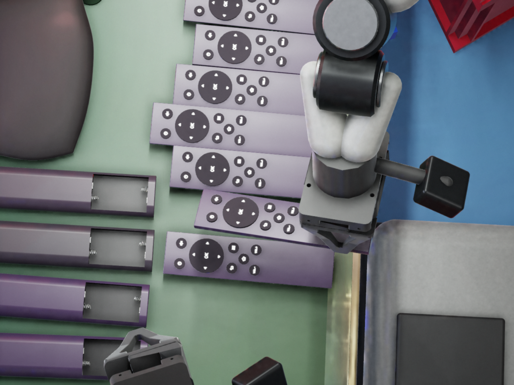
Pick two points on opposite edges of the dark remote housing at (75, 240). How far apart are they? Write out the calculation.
Physical size ≈ 4.3 cm
Endpoints: (74, 267), (77, 224)
Size in pixels = √((77 - 74)² + (267 - 224)²) = 43 px
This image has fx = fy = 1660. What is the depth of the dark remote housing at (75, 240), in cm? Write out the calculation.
Distance from the camera = focal length · physical size / size in pixels = 1660 · 4.3 / 43 = 166.0 cm
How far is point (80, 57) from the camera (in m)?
1.67
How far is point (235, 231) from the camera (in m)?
1.56
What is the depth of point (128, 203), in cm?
165.9
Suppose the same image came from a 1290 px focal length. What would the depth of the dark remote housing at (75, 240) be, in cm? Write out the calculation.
Distance from the camera = focal length · physical size / size in pixels = 1290 · 4.3 / 43 = 129.0 cm
